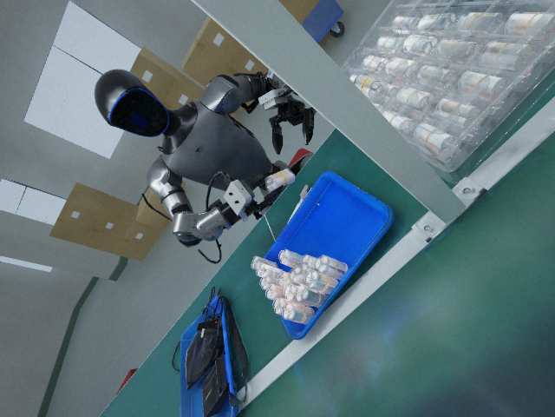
What's the as-the-crow-flies distance from the black equipment bag at <204, 356> to the filled clear tray at <546, 62>? (Unit: meters)
Around 0.936 metres
Need depth of the black power pack at <215, 381> from the camera. (Unit: meters)
Around 0.689 metres
how far away is the blue tray at <330, 220> from the camera in this shot
(Unit: meters)
Around 0.657 metres
Estimate depth: the white metal post at <324, 79>. (Unit: meters)
Around 0.257 metres
From the camera's point of view, is the black equipment bag at <204, 356> more than 0.4 metres away? (Y/N)
Y
